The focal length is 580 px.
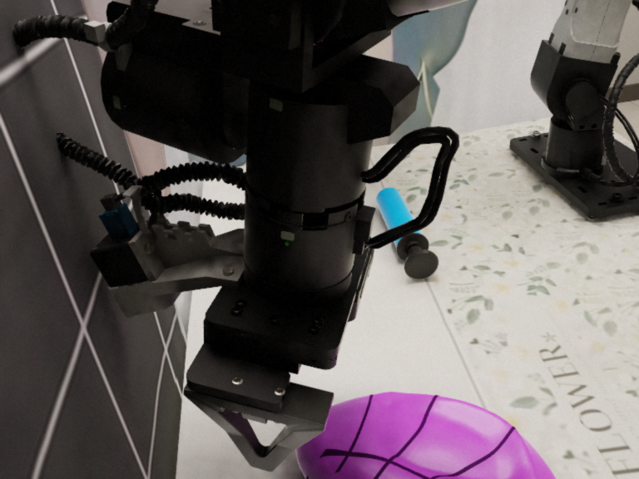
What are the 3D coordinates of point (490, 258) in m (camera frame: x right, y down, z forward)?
(0.174, 0.019, 0.591)

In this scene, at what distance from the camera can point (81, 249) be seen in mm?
316

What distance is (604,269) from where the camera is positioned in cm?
55.8

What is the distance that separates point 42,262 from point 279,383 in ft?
0.395

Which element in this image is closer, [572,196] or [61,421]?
[61,421]

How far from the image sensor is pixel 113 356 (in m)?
0.336

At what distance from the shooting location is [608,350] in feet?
1.548

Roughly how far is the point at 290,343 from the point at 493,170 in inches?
21.79

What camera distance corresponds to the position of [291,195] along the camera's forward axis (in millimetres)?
249

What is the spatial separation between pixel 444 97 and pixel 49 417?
73.3 centimetres

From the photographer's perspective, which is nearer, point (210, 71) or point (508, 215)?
point (210, 71)

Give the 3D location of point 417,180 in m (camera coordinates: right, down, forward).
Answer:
(0.125, -0.076, 0.745)

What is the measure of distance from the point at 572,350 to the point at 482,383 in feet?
0.278

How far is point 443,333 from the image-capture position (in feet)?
1.659

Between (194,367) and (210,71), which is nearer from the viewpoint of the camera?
(210,71)

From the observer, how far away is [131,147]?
0.511 m

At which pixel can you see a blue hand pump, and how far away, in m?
(425, 263), 0.558 m

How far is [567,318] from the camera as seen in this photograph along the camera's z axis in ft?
1.666
